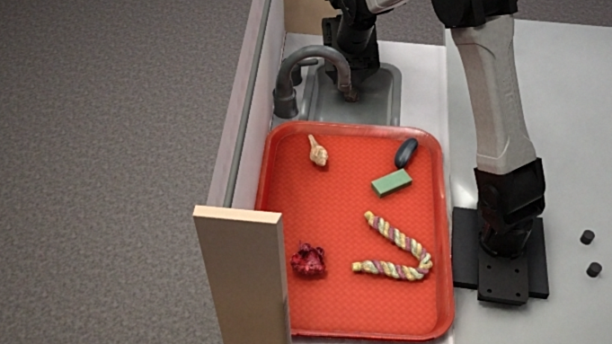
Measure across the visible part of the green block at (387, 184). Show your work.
True size ≈ 6.4 cm
Edges: (373, 191), (409, 176)
Size in the image = sqrt((409 - 373)^2 + (191 - 176)^2) = 39 px
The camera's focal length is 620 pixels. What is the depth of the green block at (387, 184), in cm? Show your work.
Distance = focal length * true size / size in the image = 620 * 6.4 / 39 = 101.7 cm
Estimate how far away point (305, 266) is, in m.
0.886
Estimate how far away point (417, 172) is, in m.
1.042
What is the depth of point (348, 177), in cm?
102.9
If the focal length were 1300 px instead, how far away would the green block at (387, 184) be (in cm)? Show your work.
Distance = focal length * true size / size in the image = 1300 * 6.4 / 39 = 213.3 cm
